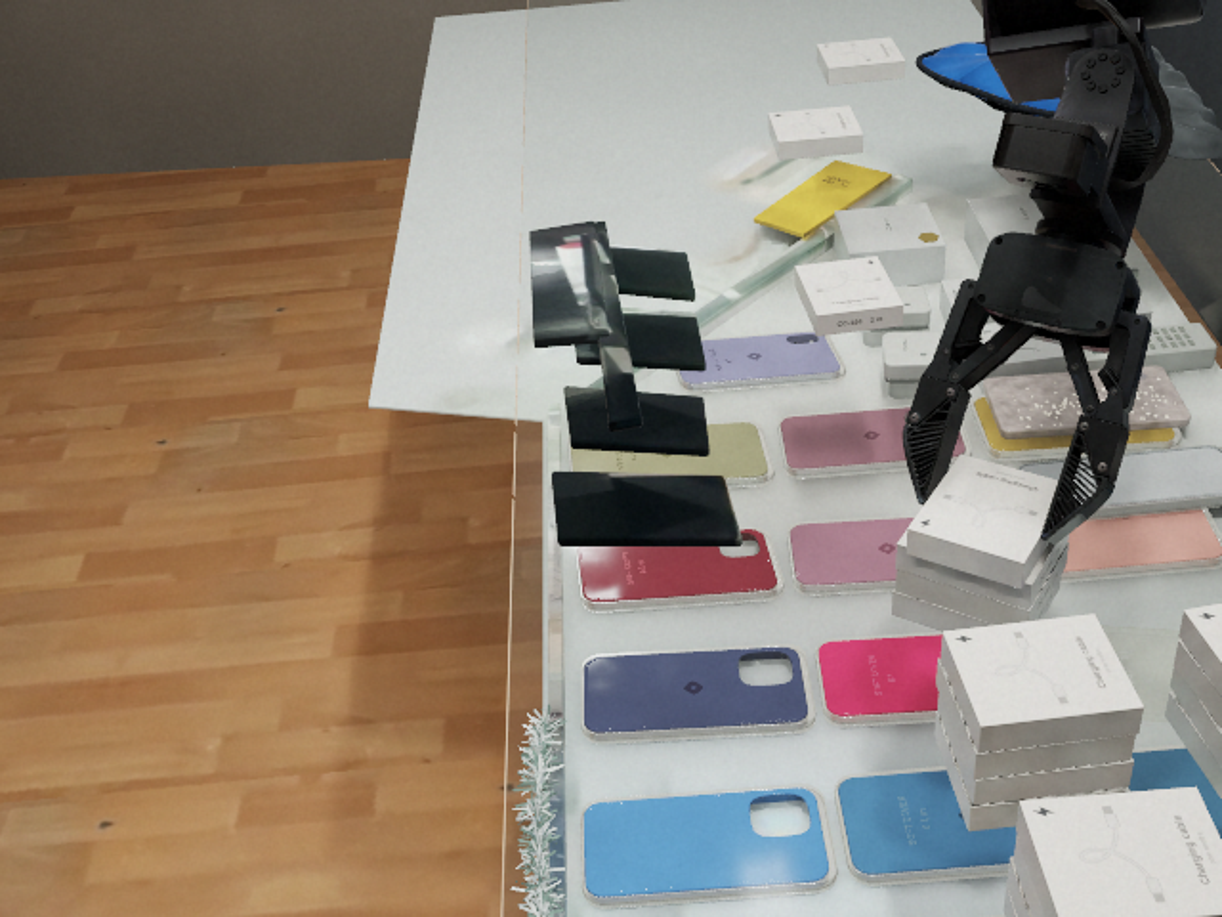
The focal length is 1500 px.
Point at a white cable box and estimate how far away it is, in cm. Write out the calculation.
Pixel: (961, 522)
Edges: (927, 500), (1040, 535)
Apparent size = √((1040 − 927)² + (535 − 500)²) = 118 px
Physical size ≈ 6.7 cm
Distance from the camera = focal length × physical size / apparent size = 1500 × 6.7 / 118 = 85.2 cm
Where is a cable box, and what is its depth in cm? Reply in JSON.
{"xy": [993, 812], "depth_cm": 75.3}
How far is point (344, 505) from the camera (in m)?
2.639
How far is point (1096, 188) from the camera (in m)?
0.795
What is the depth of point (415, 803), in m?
2.072
